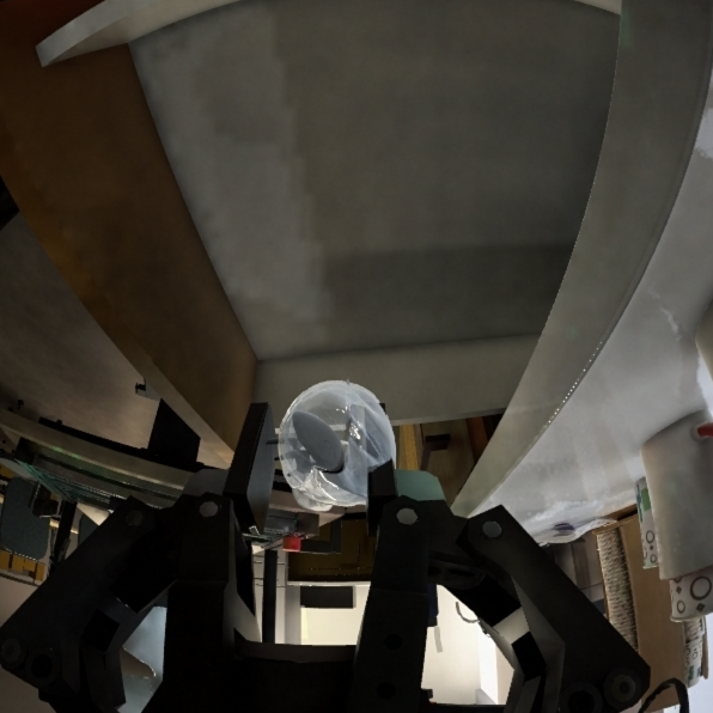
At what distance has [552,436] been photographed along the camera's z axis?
0.171m

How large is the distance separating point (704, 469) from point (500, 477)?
0.156 meters

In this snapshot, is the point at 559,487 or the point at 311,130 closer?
the point at 311,130

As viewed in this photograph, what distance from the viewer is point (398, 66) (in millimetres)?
162

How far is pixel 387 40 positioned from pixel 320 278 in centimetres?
19.5

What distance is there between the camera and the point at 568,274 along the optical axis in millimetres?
126

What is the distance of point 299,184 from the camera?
227 millimetres

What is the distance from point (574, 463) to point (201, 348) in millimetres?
291

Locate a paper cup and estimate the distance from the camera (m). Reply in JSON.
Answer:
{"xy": [676, 585], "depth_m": 0.140}

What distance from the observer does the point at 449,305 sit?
1.073ft

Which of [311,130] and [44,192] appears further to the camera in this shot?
[311,130]

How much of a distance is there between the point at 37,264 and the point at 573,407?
1.656 m

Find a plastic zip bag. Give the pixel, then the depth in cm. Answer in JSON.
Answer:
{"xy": [585, 524], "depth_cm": 45.8}

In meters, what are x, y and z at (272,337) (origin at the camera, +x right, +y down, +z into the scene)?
(-0.086, -0.019, 0.354)

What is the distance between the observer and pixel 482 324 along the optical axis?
0.350 metres

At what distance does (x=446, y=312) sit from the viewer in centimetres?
33.5

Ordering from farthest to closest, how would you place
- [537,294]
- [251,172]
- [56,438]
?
1. [56,438]
2. [537,294]
3. [251,172]

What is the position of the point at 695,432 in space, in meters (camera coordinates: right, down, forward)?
(0.238, 0.054, 0.165)

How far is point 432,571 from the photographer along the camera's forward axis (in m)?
0.072
